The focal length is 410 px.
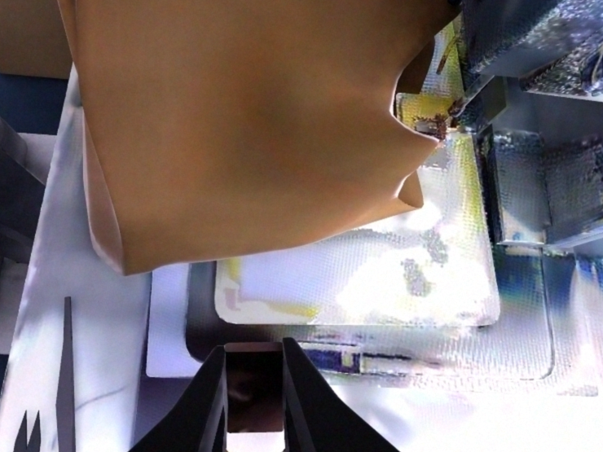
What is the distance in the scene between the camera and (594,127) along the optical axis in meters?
0.316

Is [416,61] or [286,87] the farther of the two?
[416,61]

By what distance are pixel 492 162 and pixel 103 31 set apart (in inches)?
12.31

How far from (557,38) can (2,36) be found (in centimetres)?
132.6

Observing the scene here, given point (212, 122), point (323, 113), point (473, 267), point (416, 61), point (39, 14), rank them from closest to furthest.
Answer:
point (212, 122) < point (323, 113) < point (473, 267) < point (416, 61) < point (39, 14)

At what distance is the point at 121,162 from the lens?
21.6 centimetres

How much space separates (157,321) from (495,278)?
0.267 m

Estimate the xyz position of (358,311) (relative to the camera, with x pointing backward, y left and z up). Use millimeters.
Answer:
(-316, -43, -65)

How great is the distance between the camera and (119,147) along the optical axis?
21.4cm

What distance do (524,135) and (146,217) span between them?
323 millimetres

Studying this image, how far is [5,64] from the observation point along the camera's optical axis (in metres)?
1.156

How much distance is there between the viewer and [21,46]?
108.2 centimetres

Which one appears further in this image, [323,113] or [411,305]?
[411,305]

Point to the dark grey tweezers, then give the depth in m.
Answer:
(66, 395), 0.270 m

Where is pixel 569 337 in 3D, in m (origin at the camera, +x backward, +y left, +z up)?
(-0.340, -0.209, -0.088)

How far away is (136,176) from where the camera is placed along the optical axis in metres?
0.220

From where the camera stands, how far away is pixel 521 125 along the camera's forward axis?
0.374 meters

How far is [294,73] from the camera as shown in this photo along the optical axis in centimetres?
26.0
